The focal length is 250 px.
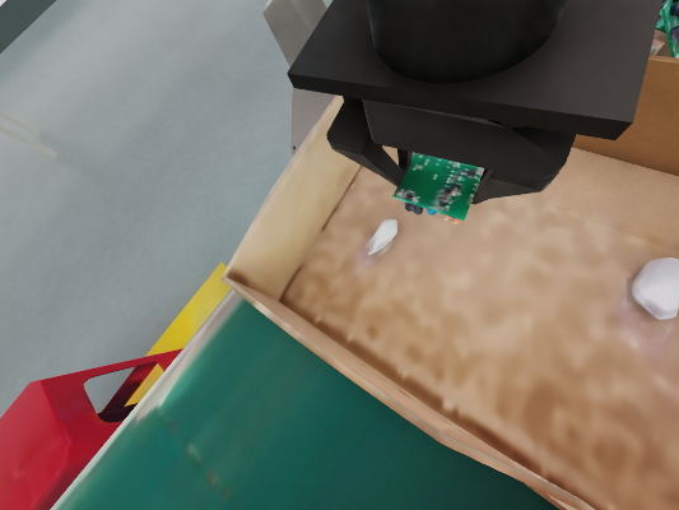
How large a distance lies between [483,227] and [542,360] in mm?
106

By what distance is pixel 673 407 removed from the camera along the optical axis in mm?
132

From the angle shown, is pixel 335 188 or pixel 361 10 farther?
pixel 335 188

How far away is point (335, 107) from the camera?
0.673 ft

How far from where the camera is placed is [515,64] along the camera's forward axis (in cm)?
6.6

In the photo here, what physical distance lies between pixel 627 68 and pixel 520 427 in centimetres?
19.6

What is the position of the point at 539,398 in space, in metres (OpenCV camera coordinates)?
(0.136, 0.097, 0.156)

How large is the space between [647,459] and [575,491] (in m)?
0.046

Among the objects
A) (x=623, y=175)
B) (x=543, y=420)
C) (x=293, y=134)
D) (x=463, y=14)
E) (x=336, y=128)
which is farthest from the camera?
(x=293, y=134)

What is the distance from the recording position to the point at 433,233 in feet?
0.700

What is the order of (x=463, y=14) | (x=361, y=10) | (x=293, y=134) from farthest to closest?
(x=293, y=134)
(x=361, y=10)
(x=463, y=14)

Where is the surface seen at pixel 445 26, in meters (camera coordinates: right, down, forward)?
(0.026, -0.055, 0.058)

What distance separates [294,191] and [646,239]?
0.264 metres

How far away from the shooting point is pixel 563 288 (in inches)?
6.63

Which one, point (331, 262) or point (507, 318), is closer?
point (507, 318)

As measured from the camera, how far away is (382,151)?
12.7cm

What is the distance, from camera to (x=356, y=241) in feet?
0.775

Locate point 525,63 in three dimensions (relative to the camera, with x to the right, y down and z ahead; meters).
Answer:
(0.052, -0.053, 0.065)

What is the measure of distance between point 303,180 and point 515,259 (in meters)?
0.181

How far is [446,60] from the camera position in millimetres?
65

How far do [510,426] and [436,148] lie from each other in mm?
186

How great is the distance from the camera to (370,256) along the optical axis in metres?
0.227

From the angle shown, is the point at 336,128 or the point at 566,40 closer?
the point at 566,40
